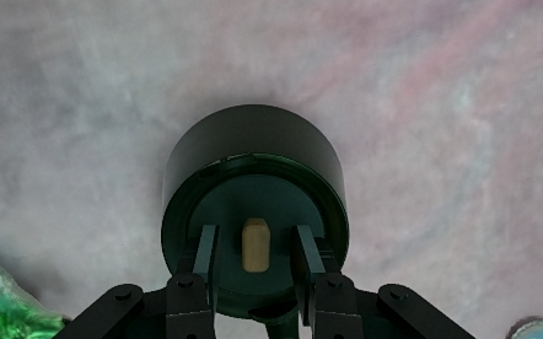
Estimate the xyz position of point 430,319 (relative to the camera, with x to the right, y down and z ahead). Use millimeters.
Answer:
(44, 42, 120)

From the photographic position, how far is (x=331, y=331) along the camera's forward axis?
0.107m

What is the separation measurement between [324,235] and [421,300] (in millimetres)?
61

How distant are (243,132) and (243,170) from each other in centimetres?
2.0

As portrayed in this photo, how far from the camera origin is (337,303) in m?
0.125

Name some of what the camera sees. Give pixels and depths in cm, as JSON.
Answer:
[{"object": "black teapot", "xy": [295, 140], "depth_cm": 18.4}]

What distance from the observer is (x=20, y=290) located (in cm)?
23.4

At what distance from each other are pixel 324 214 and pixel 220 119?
0.217 feet

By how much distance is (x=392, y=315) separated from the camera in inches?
4.90

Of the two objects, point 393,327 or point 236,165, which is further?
point 236,165

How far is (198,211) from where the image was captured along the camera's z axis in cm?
17.5

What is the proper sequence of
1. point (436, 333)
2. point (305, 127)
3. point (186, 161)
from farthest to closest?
point (305, 127), point (186, 161), point (436, 333)

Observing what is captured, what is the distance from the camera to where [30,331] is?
0.207m

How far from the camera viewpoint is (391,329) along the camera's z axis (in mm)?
128

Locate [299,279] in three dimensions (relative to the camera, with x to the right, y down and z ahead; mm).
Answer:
(10, 41, 157)

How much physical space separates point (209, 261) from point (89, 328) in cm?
4.6

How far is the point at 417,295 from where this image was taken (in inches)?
5.14

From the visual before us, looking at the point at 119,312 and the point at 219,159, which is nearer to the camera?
the point at 119,312
